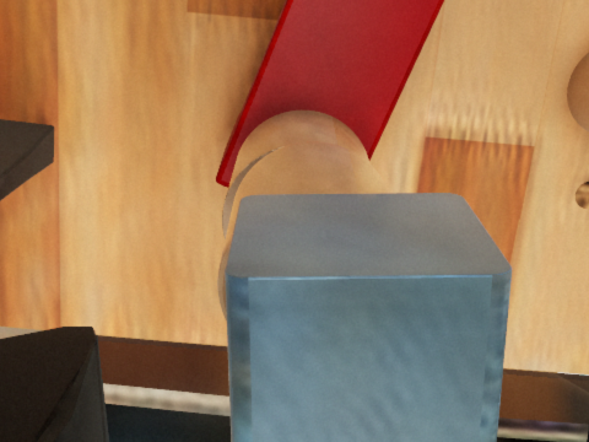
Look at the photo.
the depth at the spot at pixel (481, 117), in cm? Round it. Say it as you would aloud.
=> Twenty centimetres.
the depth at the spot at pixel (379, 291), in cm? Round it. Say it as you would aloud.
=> Eight centimetres.
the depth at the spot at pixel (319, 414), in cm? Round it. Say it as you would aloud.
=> Nine centimetres.
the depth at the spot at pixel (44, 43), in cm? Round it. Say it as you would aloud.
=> Nineteen centimetres.
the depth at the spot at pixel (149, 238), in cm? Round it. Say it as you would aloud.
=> Twenty-one centimetres.
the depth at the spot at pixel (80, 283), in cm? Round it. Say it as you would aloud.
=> Twenty-one centimetres.
